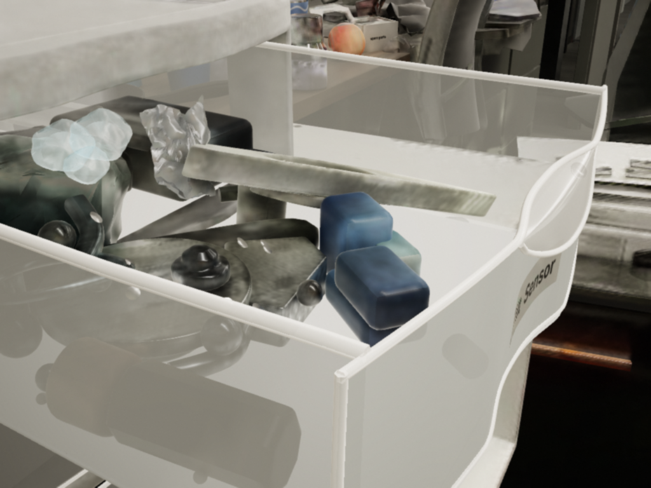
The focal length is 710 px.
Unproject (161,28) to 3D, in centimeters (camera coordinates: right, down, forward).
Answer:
(-4.3, -5.7, 18.7)

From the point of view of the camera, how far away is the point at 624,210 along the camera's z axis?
1187 millimetres

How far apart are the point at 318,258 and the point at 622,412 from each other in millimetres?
1130

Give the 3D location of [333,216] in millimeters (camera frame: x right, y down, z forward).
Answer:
(2, -7, 173)

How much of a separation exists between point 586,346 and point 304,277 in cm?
106.7

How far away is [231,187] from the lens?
0.223 meters

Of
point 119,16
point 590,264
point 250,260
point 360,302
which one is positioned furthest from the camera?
point 590,264

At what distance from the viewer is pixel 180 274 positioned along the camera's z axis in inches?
6.00

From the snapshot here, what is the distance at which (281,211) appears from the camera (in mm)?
203

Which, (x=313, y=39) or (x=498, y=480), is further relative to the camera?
(x=313, y=39)

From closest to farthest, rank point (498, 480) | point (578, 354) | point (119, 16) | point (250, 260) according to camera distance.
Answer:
point (250, 260) < point (119, 16) < point (498, 480) < point (578, 354)

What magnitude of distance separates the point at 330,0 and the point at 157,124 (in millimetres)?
1639

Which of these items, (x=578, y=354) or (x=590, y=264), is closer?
(x=578, y=354)

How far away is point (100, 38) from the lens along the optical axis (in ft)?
0.564

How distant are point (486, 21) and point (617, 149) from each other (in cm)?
61.0

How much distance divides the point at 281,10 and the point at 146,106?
0.194ft

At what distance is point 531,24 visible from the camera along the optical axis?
183.4cm

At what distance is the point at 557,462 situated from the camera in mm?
1239

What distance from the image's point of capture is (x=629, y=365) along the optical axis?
42.52 inches

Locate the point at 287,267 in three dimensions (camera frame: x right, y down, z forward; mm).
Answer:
(-9, 5, 168)

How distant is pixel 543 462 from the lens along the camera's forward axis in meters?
1.248

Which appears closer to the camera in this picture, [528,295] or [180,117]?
[528,295]

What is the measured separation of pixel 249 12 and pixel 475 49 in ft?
5.659
